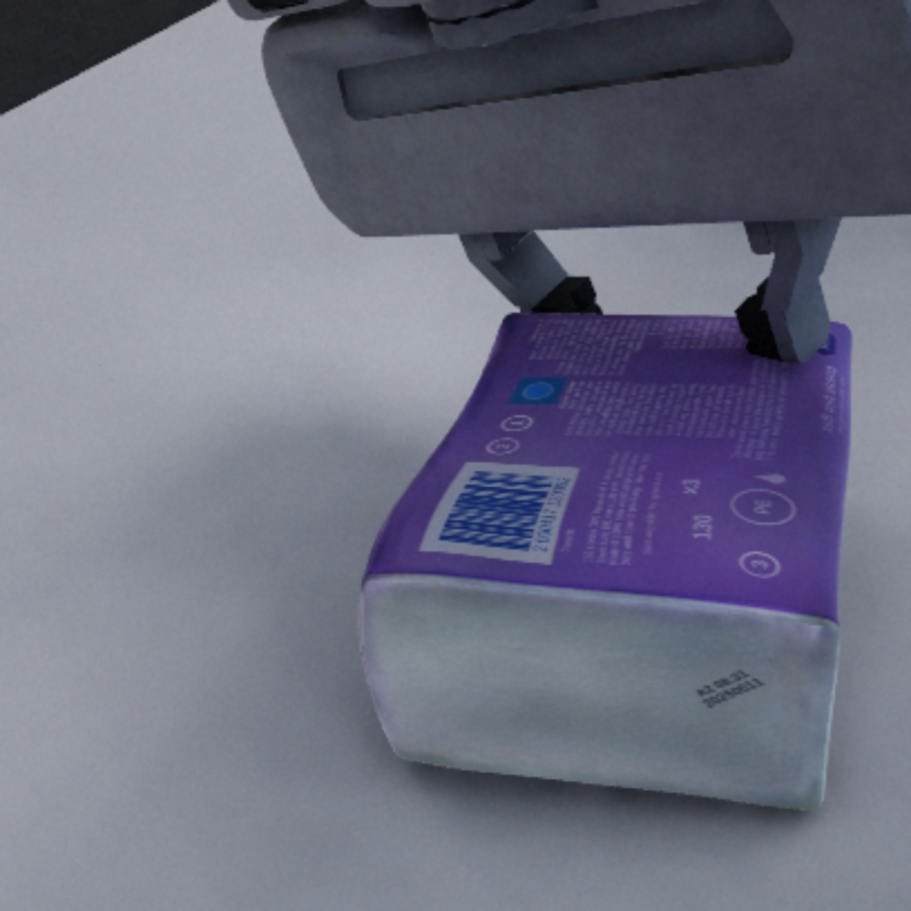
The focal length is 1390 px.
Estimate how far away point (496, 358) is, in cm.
38.6
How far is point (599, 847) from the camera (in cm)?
32.8
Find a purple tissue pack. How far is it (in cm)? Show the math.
Location: (617, 577)
Endpoints: (375, 541), (839, 567)
Apparent size = √((839 - 375)² + (567 - 541)²) = 465 px
Physical size ≈ 10.3 cm
Distance = focal length · physical size / apparent size = 1390 · 10.3 / 465 = 30.8 cm
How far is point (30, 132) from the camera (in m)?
0.774
